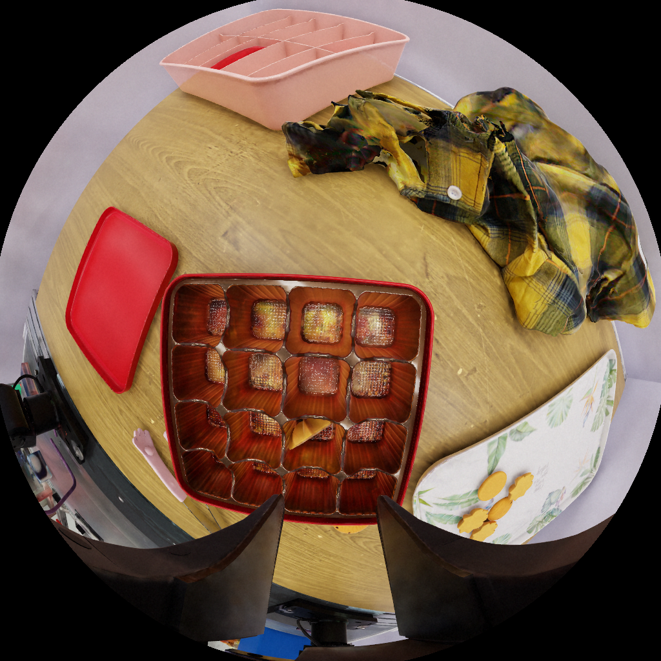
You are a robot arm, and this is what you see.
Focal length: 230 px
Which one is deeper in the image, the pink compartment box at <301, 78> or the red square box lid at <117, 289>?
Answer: red square box lid
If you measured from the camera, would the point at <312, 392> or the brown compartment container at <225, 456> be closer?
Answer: brown compartment container at <225, 456>
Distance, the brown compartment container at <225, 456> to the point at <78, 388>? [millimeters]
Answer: 307
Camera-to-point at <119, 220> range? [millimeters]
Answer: 190
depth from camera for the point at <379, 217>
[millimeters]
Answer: 194
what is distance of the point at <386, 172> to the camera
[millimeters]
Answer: 192
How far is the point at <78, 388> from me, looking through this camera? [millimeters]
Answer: 195
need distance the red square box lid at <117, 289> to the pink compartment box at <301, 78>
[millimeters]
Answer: 299
